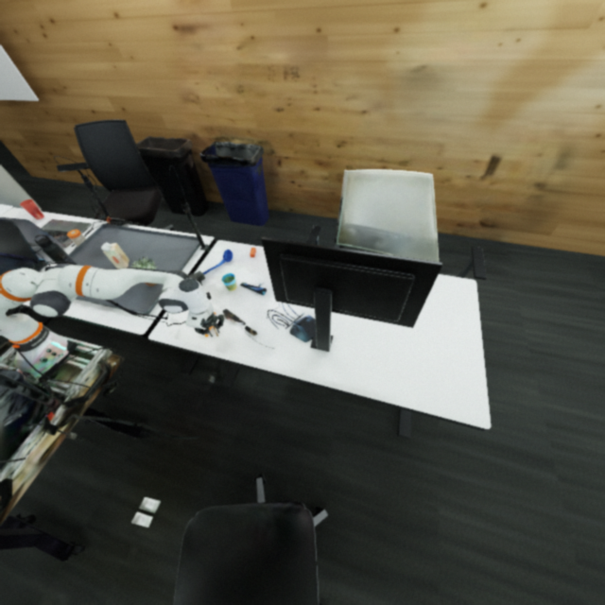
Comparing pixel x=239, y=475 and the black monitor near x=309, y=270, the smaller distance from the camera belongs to the black monitor near x=309, y=270.
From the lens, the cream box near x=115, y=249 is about 1.6 m away.
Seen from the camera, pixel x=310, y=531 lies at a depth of 1.0 m.
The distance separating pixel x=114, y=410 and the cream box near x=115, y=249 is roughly 1.1 m.
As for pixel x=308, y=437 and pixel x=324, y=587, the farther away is pixel x=308, y=437.
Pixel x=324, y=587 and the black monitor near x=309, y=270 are 1.5 m apart.
